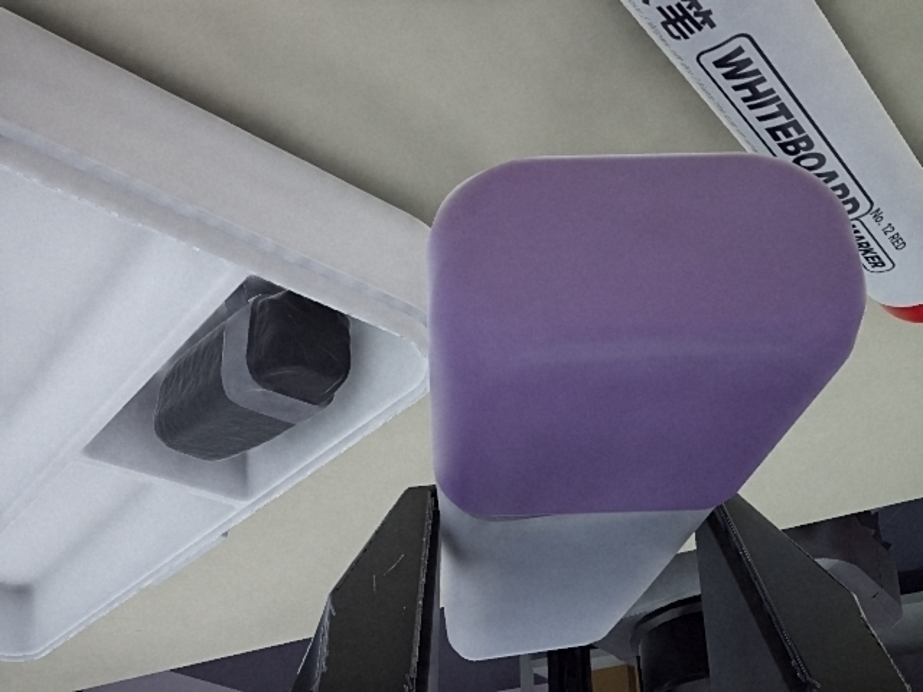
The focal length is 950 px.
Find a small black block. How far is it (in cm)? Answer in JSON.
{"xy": [255, 353], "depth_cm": 13.8}
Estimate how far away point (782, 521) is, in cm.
22.6
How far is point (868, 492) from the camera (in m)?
0.213
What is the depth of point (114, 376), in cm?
13.9
